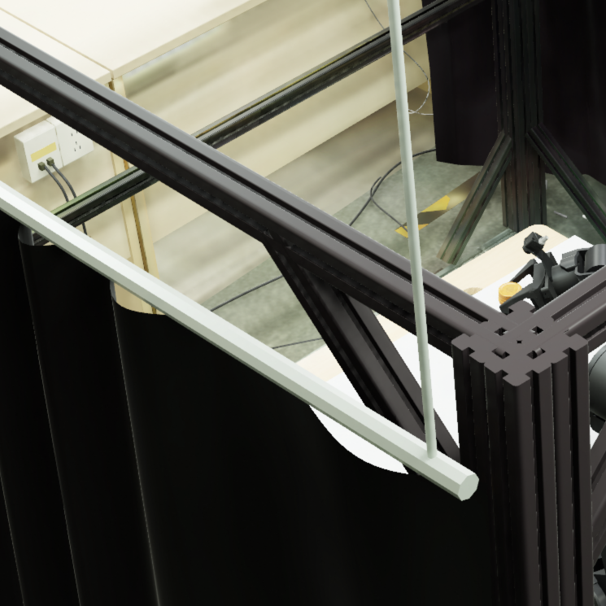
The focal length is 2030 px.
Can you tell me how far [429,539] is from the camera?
1655 mm

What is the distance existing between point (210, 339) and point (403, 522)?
0.800 feet

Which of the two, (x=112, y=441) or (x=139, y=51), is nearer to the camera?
(x=112, y=441)

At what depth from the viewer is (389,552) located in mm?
1682

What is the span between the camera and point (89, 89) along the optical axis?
2024 millimetres

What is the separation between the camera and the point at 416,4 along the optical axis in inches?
200.37

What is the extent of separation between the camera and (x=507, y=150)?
4895 mm

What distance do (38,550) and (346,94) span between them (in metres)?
2.900

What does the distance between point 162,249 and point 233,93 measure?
593 mm

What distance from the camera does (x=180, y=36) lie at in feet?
15.022

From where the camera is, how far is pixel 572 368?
1639 mm

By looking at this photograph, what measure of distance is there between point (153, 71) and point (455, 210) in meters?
1.008

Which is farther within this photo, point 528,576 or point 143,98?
point 143,98

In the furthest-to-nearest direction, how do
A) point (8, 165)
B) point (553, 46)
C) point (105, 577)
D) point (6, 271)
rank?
1. point (553, 46)
2. point (8, 165)
3. point (105, 577)
4. point (6, 271)

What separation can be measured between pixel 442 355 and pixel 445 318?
6.731 ft

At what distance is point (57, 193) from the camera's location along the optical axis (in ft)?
14.946

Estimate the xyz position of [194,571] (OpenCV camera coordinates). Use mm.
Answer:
(-107, 265, 2005)

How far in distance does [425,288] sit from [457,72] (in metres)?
3.452

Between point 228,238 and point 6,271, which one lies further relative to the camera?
point 228,238

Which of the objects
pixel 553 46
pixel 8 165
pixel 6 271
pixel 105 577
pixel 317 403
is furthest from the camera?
pixel 553 46

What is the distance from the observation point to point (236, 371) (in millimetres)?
1824

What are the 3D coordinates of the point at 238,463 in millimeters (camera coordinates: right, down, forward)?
(-60, 149, 1893)

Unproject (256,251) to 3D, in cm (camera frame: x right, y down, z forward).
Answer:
(-11.8, -13.1, 517.4)
